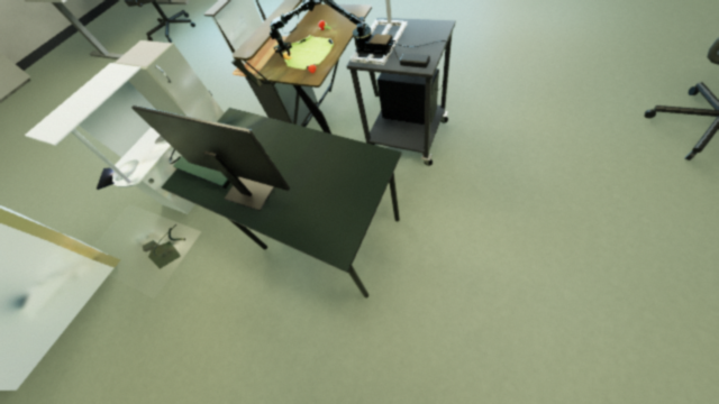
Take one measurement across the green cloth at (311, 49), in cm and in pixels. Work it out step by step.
Actual size ≈ 30.7 cm
Endpoints: (285, 62), (332, 41)
Size in the image = sqrt((332 - 285)^2 + (62 - 41)^2) = 51 px
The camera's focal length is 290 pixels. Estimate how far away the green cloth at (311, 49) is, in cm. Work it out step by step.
Distance = focal length * actual size / size in the image = 290 * 30.7 / 51 = 174.6 cm
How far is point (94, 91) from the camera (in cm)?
162.7
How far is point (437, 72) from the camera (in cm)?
182.7
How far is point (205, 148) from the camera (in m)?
1.14
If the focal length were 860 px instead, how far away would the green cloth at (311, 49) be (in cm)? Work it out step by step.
Distance = focal length * actual size / size in the image = 860 * 30.7 / 51 = 517.7 cm
